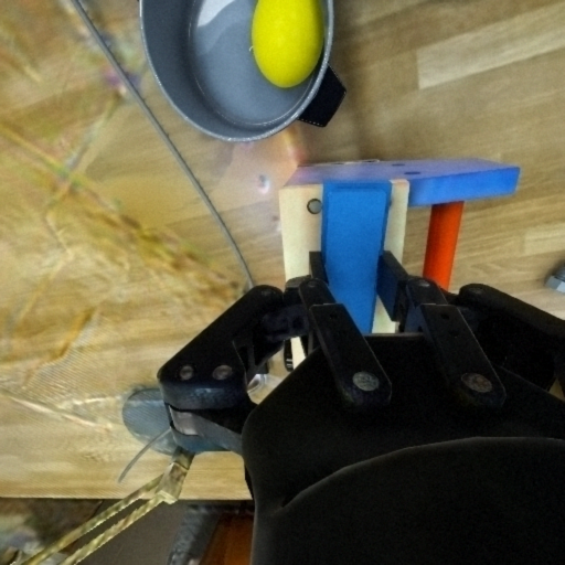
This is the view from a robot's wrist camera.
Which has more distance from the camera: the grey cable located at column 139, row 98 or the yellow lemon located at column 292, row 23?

the grey cable

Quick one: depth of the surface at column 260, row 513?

5.4 centimetres

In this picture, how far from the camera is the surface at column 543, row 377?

10.2 centimetres

